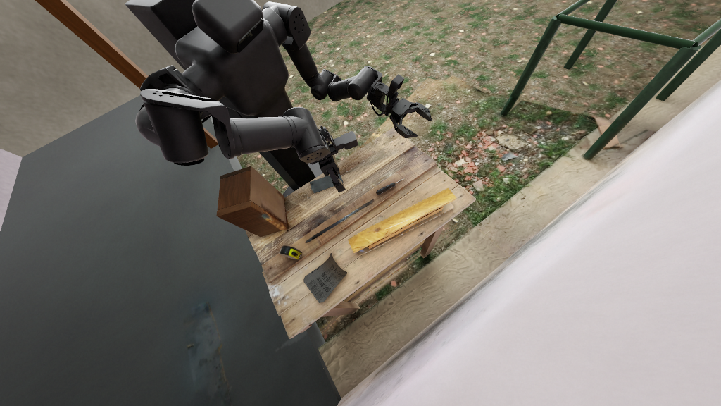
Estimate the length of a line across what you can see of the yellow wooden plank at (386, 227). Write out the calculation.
Real size ≈ 43.6 cm
Edge pixels: (350, 245), (453, 194)
Size in the image = sqrt((453 - 350)^2 + (245 - 194)^2) = 115 px
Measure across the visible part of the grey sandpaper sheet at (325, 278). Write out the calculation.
Real size ≈ 13.7 cm
Edge pixels: (311, 292), (339, 266)
Size in the image = sqrt((339 - 311)^2 + (292 - 266)^2) = 38 px
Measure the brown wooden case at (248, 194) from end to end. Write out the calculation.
Real size ≈ 26.9 cm
Edge pixels: (245, 167), (253, 233)
Size in the image = sqrt((253 - 245)^2 + (233 - 167)^2) = 66 px
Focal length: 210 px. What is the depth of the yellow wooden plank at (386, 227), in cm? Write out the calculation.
Depth = focal length * real size / size in the image = 210 * 43.6 / 115 = 79.6 cm
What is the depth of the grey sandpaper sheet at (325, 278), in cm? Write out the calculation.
Depth = focal length * real size / size in the image = 210 * 13.7 / 38 = 75.7 cm
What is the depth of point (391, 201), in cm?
89.8
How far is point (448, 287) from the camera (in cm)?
142.9
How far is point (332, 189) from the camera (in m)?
0.968
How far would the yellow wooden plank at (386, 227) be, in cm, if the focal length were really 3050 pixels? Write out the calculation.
Depth = focal length * real size / size in the image = 3050 * 43.6 / 115 = 1156.3 cm
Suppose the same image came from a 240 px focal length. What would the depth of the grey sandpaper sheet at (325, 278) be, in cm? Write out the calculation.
Depth = focal length * real size / size in the image = 240 * 13.7 / 38 = 86.5 cm
